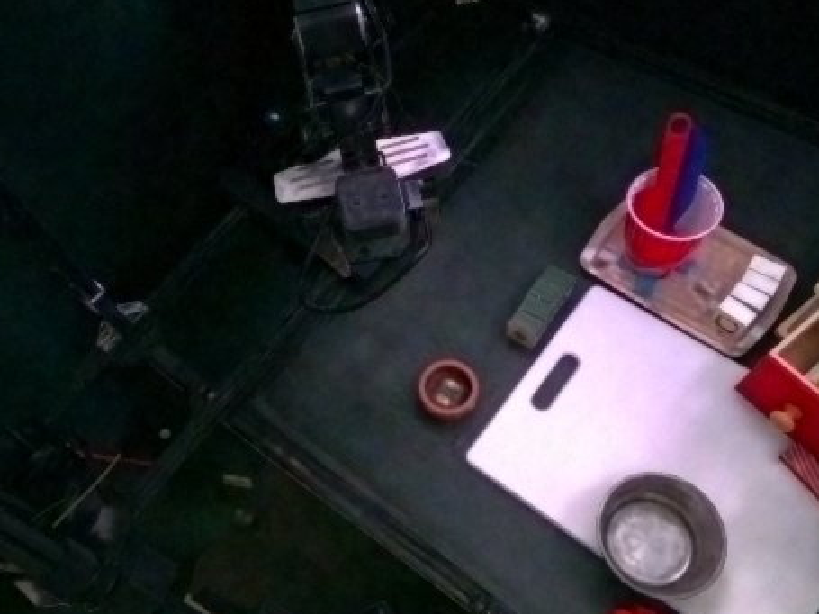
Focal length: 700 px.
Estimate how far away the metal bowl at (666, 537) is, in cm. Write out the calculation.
True size ≈ 12.2 cm
Opposite edges: (596, 535), (726, 535)
Size in pixels = 726 − 596 = 130 px
Distance from the camera = focal length × true size / size in pixels = 700 × 12.2 / 130 = 65.7 cm
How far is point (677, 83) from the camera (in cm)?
98.0
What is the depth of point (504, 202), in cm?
92.7
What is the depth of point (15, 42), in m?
0.580
